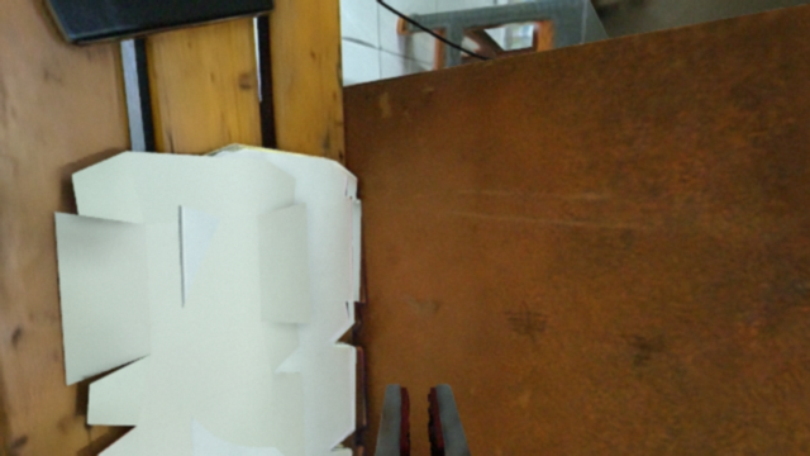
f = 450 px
For the fingertips to meet the surface at (246, 183), what sideways, vertical and forward/back shift is required? Report lengths in cm.
left 13.2 cm; up 8.6 cm; forward 20.2 cm

The distance from the gripper fingertips to the flattened white carton at (317, 359) is what? Report lengths in cm.
approximately 28.9 cm

In order to align with the box at (239, 393), should the arm translate left or right?
left

